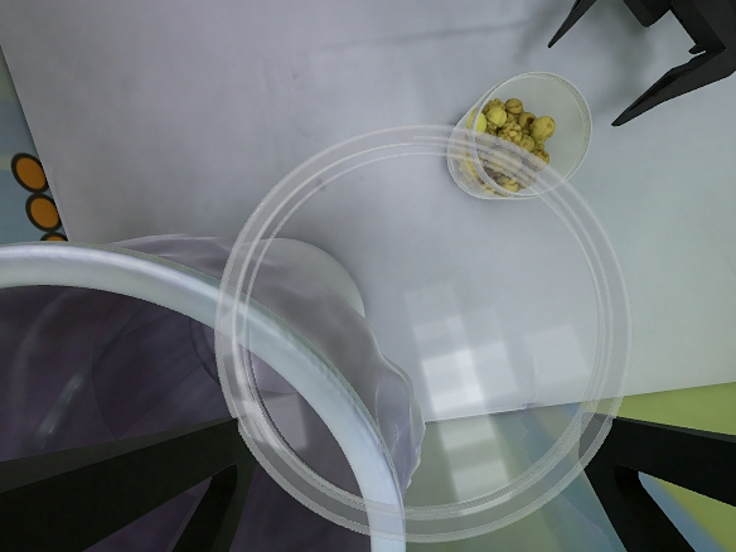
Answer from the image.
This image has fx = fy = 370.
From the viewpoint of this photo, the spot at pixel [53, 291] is 21.3cm away.
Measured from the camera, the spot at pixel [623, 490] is 8.2cm away.
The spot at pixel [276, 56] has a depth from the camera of 39.7cm.
